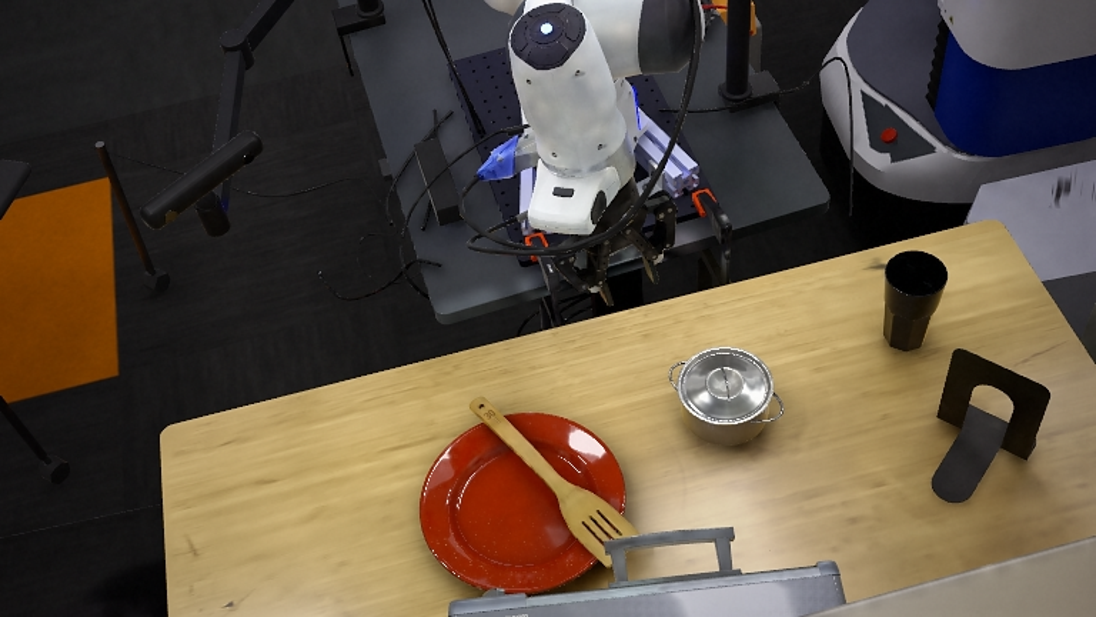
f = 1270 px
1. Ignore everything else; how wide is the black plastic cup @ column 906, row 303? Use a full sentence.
For the black plastic cup @ column 906, row 303, the width is 0.07 m.
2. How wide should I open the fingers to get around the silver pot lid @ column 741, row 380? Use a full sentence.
A gripper closing on the silver pot lid @ column 741, row 380 needs an opening of about 0.12 m.
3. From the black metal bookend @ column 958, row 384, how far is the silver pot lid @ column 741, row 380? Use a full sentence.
The distance of the black metal bookend @ column 958, row 384 from the silver pot lid @ column 741, row 380 is about 0.26 m.
